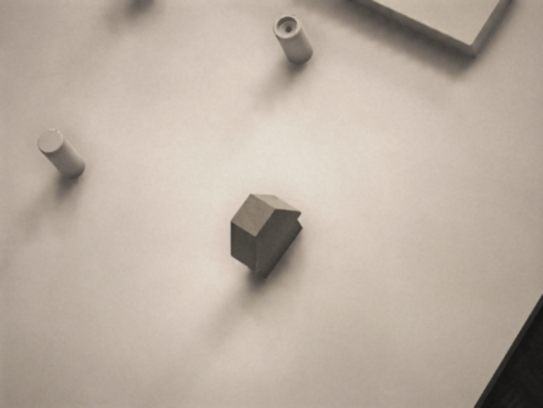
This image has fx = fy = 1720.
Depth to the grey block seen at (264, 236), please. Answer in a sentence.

That's 46.8 centimetres.

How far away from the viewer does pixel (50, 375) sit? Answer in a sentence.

The depth is 49.2 centimetres.

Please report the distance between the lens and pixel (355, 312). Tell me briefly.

47.6 centimetres from the camera.

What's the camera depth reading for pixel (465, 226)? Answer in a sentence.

I'd say 47.8 centimetres.

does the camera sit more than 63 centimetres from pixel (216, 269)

No

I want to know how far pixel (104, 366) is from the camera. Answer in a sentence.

That's 48.9 centimetres.

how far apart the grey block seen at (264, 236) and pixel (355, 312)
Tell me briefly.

Close to 3.4 centimetres.

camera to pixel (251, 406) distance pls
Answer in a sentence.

The depth is 47.3 centimetres.

